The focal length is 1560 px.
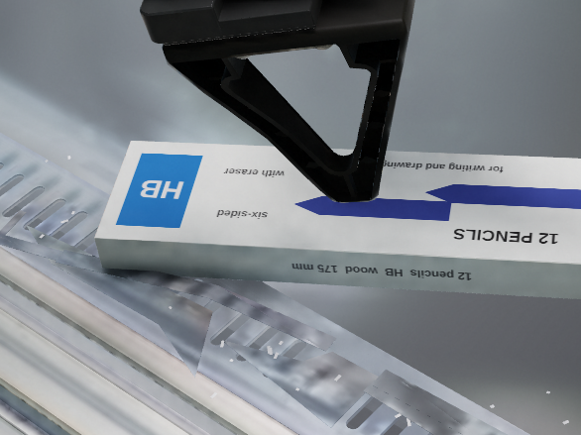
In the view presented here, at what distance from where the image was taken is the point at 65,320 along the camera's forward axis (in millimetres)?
494

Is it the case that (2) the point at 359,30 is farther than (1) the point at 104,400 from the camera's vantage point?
No

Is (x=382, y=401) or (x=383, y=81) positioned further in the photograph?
(x=382, y=401)

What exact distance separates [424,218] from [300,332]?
5.4 cm

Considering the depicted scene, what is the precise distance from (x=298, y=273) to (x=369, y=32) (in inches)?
5.22

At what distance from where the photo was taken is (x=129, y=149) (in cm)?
52.8

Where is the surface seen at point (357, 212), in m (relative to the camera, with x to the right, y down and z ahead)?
(0.021, -0.002, 0.494)

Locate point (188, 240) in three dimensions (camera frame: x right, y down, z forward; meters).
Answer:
(-0.032, 0.007, 0.492)

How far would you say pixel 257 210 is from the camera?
499 millimetres

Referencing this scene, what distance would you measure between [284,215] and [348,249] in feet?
0.087

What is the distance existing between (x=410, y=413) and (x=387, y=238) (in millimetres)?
61

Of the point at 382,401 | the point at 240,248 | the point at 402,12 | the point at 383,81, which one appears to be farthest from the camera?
the point at 240,248

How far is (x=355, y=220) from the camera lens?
49.1 cm

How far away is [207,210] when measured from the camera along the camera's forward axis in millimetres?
501

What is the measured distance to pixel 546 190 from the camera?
492 mm

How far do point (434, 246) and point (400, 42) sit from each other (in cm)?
11.5

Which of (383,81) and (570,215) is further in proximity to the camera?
(570,215)

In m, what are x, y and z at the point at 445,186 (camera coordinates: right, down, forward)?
(0.050, -0.010, 0.498)

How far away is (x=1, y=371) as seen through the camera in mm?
480

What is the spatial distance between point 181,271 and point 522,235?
109mm

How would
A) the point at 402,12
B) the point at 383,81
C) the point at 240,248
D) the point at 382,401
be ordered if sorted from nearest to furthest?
the point at 402,12, the point at 383,81, the point at 382,401, the point at 240,248

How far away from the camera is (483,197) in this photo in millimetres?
493

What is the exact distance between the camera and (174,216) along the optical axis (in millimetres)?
501
